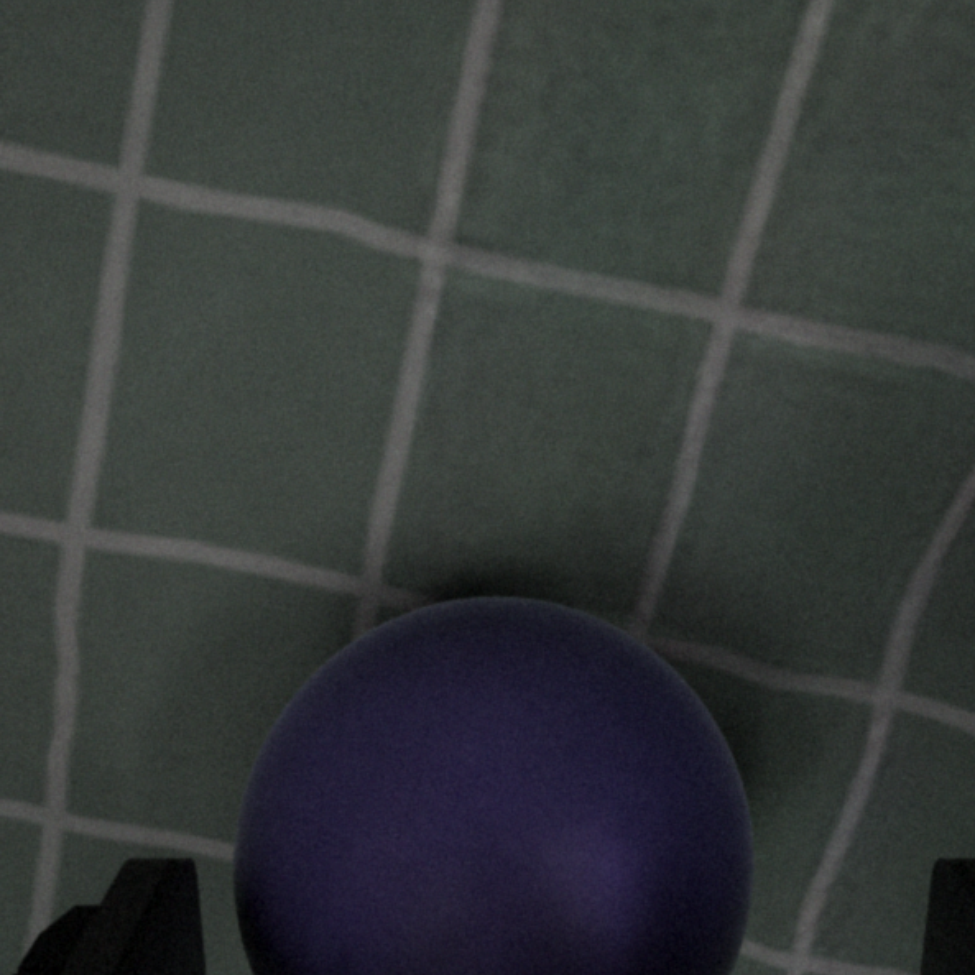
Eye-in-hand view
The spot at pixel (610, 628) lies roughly 33 mm from the fingertips.
